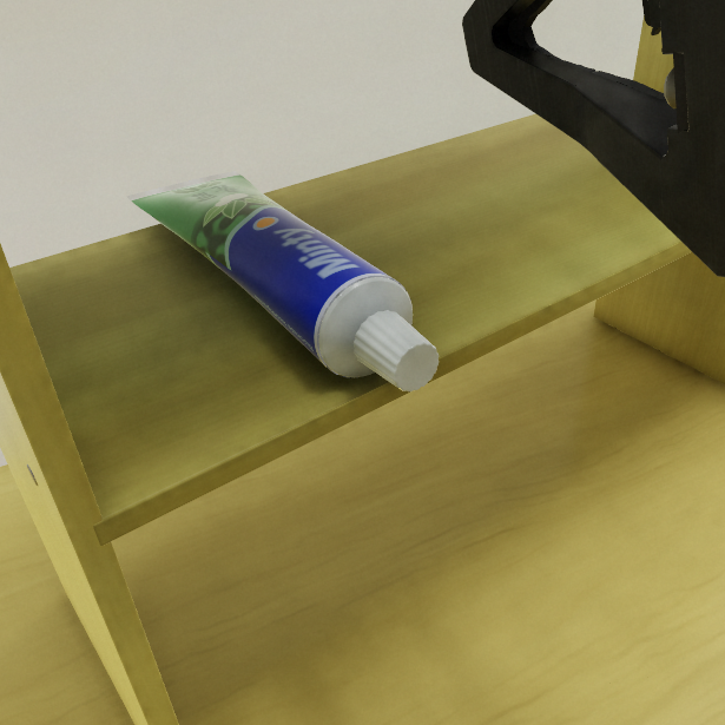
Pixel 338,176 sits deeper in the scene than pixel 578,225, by 5.3 cm.
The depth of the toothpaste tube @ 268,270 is 23.1 cm.
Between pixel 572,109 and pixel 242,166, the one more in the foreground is pixel 572,109.
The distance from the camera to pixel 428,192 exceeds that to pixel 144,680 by 12.0 cm.
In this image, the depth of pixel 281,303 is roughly 22.4 cm.
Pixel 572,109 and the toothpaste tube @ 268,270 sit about 12.4 cm from each other.
